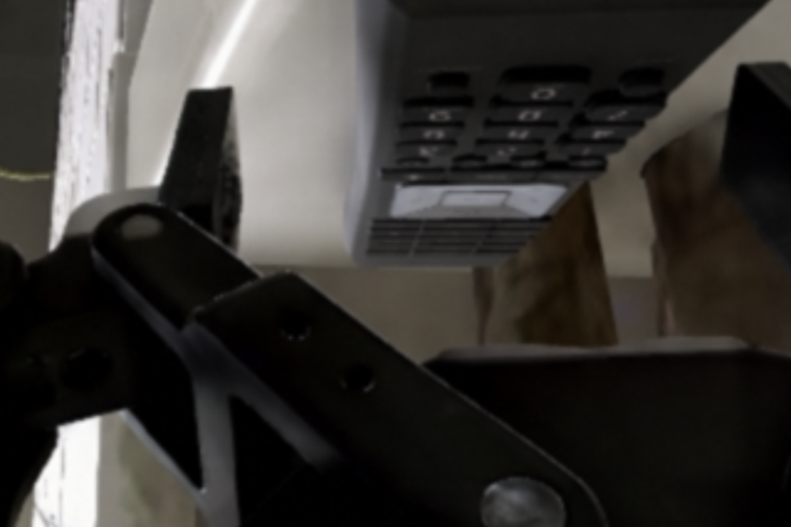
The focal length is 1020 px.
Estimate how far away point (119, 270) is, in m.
0.109
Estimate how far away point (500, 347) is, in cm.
10.0
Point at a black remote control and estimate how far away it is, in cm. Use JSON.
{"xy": [507, 100], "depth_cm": 14.1}
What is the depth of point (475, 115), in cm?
15.0
